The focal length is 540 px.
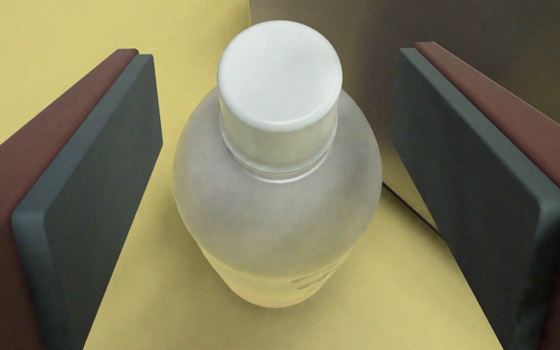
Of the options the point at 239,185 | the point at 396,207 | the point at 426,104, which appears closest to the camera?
the point at 426,104

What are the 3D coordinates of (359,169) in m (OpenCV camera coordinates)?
(0.021, -0.002, 0.143)

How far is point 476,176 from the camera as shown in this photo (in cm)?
6.7

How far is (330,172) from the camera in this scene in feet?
0.444

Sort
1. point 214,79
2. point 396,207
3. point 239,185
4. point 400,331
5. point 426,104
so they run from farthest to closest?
point 214,79
point 396,207
point 400,331
point 239,185
point 426,104

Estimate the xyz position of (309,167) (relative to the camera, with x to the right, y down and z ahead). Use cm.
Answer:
(0.7, -0.2, 13.0)

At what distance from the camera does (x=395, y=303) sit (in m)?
0.288

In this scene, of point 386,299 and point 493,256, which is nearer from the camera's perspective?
point 493,256

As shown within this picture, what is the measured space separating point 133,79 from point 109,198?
0.080 ft

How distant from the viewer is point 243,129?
0.359ft

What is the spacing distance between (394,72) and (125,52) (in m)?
0.108

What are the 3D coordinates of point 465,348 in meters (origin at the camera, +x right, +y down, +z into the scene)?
(0.095, 0.089, 0.282)

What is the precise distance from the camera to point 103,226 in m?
0.070

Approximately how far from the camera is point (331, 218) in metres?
0.141

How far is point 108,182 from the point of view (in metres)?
0.072

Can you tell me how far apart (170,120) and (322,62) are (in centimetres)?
22.3

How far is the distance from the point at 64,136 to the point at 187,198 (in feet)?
0.278

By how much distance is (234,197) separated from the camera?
13.6cm

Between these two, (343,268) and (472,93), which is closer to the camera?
(472,93)

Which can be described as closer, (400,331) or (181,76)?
(400,331)

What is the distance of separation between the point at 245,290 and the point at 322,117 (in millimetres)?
119

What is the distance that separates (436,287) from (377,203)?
15.0cm

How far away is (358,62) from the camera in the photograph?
0.639 ft
